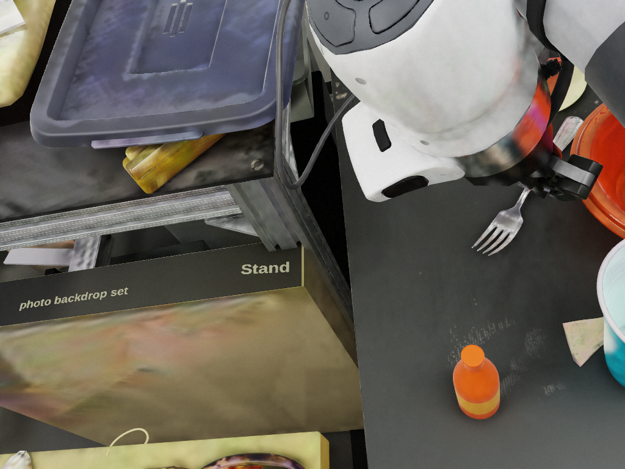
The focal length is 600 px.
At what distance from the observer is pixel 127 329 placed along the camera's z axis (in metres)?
0.758

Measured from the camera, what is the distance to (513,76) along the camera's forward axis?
0.291 m

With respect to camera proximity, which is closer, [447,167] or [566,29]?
[566,29]

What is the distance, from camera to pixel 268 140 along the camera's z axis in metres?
0.589

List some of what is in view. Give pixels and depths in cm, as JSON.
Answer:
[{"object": "orange bottle", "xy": [478, 389], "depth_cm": 42.1}]

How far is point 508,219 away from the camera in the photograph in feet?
1.829

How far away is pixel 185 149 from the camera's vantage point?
58.1 centimetres

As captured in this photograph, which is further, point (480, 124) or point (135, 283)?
point (135, 283)

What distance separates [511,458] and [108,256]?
1.056 meters

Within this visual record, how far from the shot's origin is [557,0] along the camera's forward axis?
0.822 ft

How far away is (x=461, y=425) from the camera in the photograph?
1.579 feet

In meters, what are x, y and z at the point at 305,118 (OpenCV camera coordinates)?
(-0.010, -0.170, 0.881)

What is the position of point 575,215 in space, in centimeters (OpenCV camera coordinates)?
(23.8, -1.7, 54.4)

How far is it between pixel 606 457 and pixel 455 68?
0.339 meters

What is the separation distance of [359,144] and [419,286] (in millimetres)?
197

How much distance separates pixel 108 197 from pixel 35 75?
0.185m

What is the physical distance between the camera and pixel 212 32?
64.0 centimetres

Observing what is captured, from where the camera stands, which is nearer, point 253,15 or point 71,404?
point 253,15
